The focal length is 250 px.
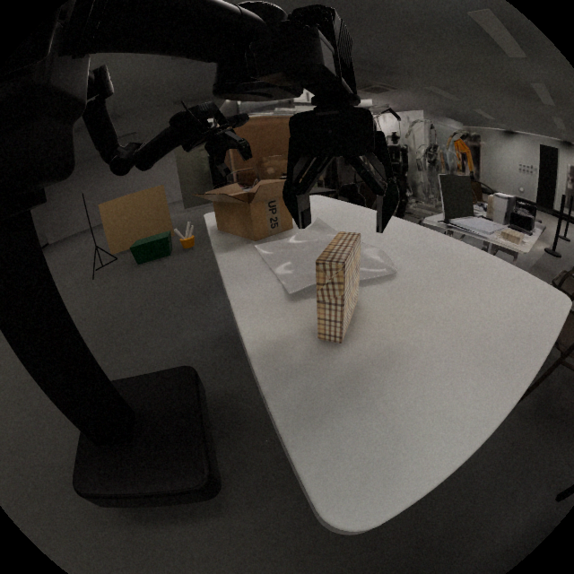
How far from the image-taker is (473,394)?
0.18m

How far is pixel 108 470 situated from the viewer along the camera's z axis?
521 mm

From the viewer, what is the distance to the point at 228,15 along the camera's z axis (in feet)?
0.40

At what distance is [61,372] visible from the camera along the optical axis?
44.5 centimetres

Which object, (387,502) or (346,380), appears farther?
(346,380)

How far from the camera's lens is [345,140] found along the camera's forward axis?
0.635ft

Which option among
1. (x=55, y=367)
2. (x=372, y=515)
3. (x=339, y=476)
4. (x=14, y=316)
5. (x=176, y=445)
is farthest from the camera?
(x=176, y=445)

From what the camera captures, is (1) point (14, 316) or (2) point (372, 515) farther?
(1) point (14, 316)

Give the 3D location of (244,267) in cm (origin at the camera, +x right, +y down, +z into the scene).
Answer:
(-8.5, -3.9, 49.2)

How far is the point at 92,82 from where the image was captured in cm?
36.2

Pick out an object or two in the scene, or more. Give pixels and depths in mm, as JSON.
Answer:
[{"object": "beige plaid box", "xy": [342, 265], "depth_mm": 230}, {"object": "brown carton", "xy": [270, 213], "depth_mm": 631}]

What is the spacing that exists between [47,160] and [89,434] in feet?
2.76

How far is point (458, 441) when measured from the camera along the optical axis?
147 mm

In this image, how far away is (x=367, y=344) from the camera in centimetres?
27.3

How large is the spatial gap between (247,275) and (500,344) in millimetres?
424

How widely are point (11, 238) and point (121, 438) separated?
2.314 feet

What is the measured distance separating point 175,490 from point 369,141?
0.90 m

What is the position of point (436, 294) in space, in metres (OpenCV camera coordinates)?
(0.236, 0.012, 0.344)
